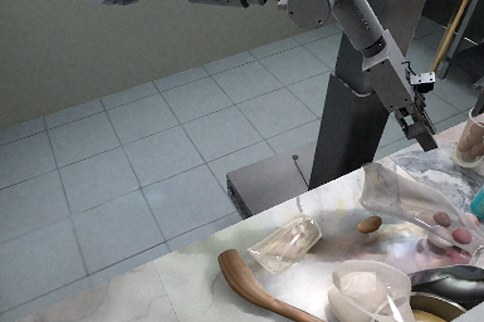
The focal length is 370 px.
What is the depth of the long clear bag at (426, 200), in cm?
72.2
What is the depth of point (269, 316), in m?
0.704
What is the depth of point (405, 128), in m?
0.638
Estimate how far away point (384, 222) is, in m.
0.822
